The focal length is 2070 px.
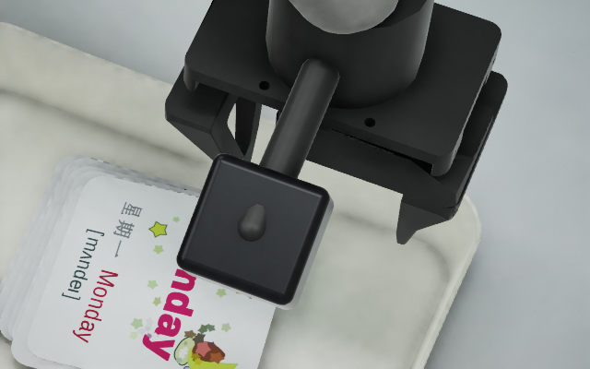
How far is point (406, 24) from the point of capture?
70.1 centimetres

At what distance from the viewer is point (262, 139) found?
93.8cm

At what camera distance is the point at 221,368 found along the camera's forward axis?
2.900ft

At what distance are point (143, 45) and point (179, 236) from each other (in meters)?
0.126

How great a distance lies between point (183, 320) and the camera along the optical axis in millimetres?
897

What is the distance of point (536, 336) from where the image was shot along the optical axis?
92.3 cm

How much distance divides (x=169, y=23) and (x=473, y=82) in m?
0.303

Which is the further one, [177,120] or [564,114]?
[564,114]

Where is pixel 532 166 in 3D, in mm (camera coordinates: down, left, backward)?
(-8, -112, -976)

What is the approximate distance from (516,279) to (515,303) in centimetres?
1.3

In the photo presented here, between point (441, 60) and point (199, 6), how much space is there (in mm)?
296

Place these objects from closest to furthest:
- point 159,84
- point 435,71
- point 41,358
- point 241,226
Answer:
point 241,226
point 435,71
point 41,358
point 159,84

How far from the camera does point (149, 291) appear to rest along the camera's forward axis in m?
0.904

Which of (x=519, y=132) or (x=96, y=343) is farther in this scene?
(x=519, y=132)

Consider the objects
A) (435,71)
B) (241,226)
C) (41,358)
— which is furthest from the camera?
(41,358)

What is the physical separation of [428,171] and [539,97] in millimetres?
275

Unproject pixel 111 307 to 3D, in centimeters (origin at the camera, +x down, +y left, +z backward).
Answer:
(5.3, 8.0, -89.9)

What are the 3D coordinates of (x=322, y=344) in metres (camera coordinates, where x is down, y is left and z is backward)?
(0.070, -0.012, -0.910)

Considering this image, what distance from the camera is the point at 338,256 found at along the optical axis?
3.074 feet

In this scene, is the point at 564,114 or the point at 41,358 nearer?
the point at 41,358

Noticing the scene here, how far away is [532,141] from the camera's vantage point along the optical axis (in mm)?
984

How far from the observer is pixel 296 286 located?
686mm

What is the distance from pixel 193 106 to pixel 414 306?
0.203 metres
